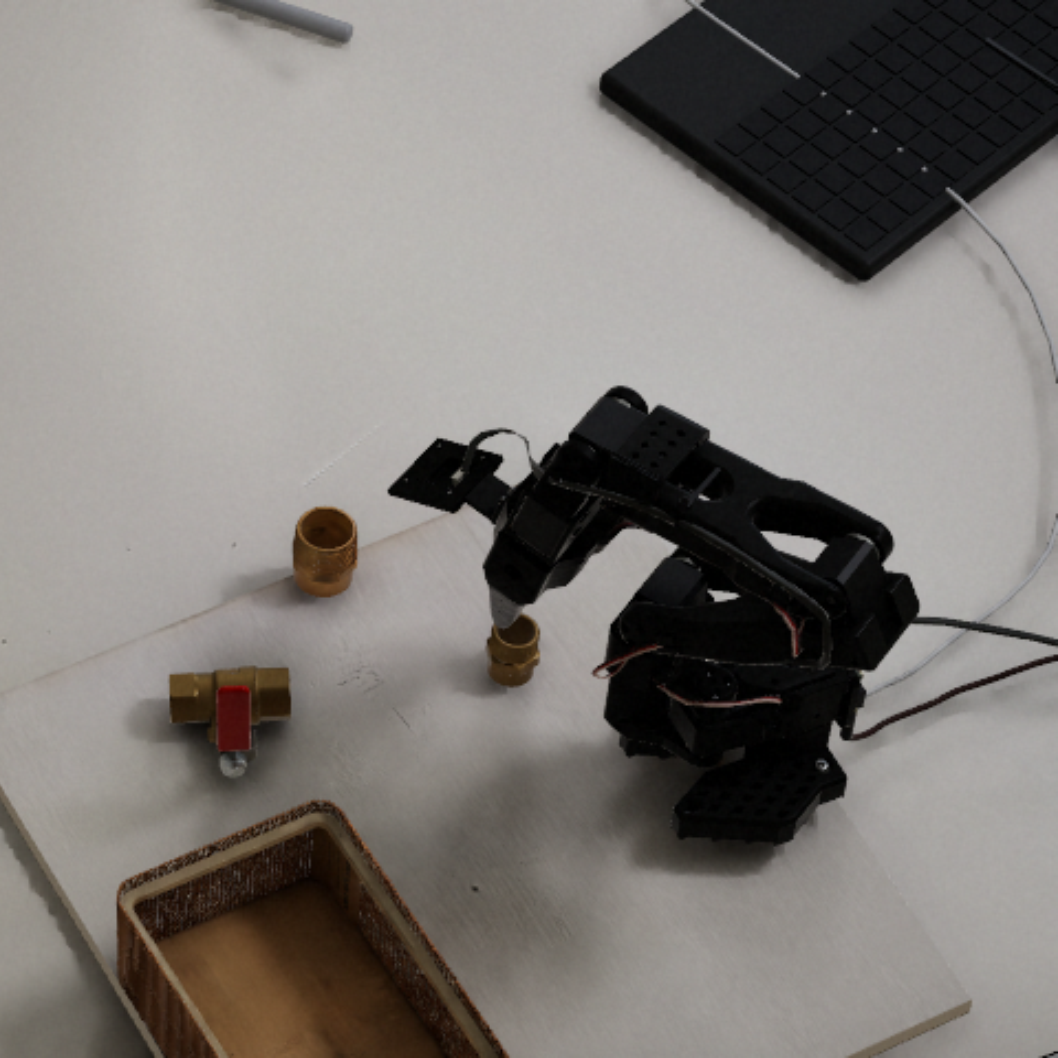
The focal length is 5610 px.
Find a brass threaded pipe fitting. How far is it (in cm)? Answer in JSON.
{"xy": [331, 538], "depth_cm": 289.1}
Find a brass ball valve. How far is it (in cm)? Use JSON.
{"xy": [192, 695], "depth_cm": 280.3}
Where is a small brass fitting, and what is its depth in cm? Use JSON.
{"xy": [523, 651], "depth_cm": 283.1}
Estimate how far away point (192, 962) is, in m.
2.724
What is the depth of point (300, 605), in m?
2.879
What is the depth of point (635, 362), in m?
3.014
